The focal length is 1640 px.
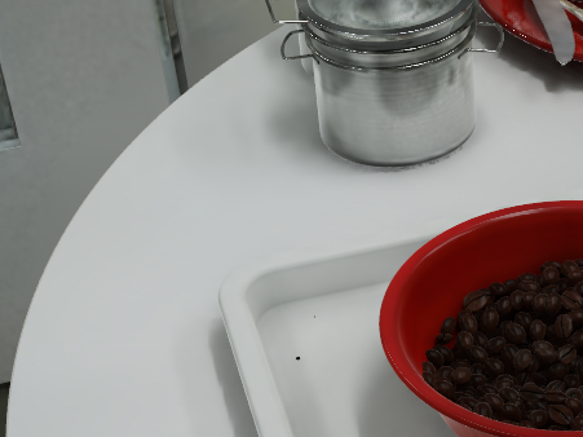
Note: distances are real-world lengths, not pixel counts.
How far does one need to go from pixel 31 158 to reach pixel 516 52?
880 millimetres

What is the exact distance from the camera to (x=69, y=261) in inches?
34.55

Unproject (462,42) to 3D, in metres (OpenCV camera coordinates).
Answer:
(0.093, -0.096, 0.891)

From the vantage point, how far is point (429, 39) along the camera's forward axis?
883 mm

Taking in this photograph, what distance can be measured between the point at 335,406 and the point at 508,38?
0.359 metres

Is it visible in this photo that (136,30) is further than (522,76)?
Yes

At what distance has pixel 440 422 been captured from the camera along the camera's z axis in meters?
0.734

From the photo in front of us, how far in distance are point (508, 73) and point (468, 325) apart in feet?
0.928

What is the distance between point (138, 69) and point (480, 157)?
0.885 m

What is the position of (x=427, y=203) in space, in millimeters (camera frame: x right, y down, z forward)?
(74, -8, 886)

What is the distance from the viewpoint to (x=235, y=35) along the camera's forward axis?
1911 mm

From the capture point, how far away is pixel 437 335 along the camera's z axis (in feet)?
2.434

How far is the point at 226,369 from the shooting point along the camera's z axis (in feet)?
2.592

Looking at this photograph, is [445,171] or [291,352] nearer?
[291,352]

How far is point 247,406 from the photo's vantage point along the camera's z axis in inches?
30.16

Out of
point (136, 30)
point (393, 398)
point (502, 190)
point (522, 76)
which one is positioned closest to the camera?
point (393, 398)

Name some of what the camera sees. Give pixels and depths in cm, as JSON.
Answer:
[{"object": "red bowl", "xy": [429, 303], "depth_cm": 74.5}, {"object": "silver metal container", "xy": [371, 133], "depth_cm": 90.5}]

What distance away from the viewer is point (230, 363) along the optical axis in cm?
79.3
